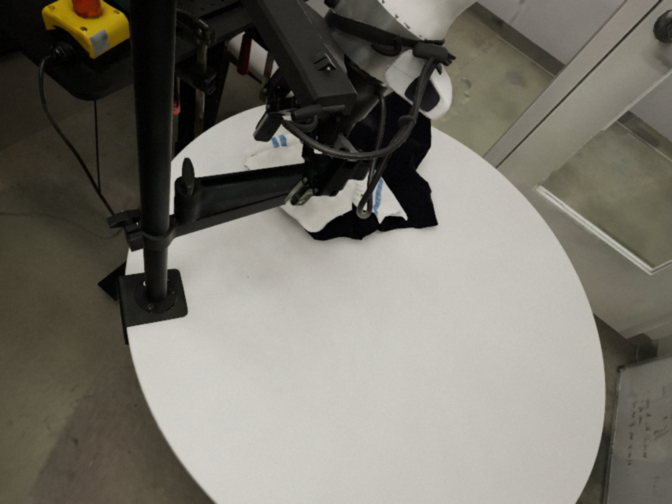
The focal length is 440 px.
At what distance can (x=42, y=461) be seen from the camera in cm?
105.5

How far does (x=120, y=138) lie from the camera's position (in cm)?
157.9

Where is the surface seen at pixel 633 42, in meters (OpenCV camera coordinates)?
(0.870, -0.612, 1.281)

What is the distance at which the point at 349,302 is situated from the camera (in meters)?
0.73

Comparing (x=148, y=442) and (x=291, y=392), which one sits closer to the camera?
(x=291, y=392)

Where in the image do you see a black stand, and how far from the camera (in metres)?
(160, 38), 0.278 metres

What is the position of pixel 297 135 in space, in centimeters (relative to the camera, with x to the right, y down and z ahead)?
(-2.4, -7.2, 27.1)

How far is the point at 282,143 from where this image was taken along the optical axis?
769 millimetres

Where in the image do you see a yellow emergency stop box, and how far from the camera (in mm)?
(73, 38), 584 mm

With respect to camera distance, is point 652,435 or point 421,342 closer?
point 421,342

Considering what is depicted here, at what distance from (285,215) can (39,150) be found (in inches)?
45.16

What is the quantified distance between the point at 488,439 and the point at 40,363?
1.12 m

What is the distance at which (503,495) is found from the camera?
0.66 m

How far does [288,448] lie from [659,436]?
152.9 centimetres

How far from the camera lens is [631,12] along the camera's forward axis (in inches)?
48.81

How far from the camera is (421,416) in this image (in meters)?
0.68

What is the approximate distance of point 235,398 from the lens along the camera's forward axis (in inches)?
23.54

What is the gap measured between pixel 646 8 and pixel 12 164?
1.94m

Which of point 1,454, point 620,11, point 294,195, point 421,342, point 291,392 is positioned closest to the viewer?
point 294,195
